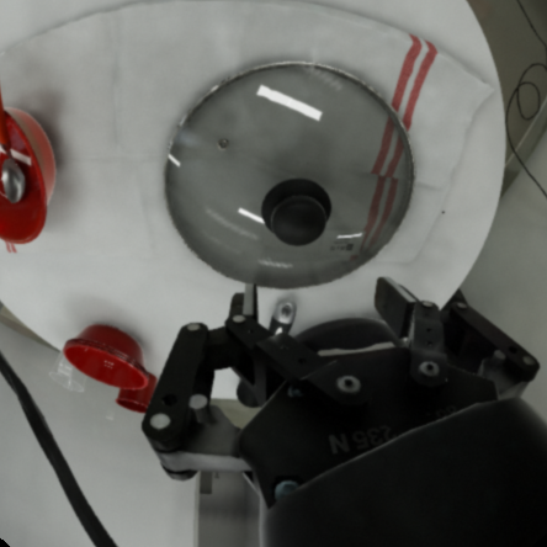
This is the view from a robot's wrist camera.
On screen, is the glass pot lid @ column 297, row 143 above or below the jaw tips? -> Above
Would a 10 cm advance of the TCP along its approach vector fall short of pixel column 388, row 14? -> No
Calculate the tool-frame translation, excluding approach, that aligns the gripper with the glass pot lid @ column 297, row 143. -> 0.3 cm to the left, 9.1 cm up
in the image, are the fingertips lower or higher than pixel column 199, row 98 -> Lower
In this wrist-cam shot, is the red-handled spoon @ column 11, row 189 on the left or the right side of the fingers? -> Left
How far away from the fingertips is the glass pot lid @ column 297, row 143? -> 11.3 cm
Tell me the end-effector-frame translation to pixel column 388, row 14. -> 7.4 cm to the right, 21.3 cm up, 4.9 cm forward
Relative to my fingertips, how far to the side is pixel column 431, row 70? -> 11.5 cm to the right
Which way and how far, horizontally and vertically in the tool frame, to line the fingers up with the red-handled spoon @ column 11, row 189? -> 32.9 cm to the left, 7.4 cm up
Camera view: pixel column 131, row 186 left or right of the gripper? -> Left
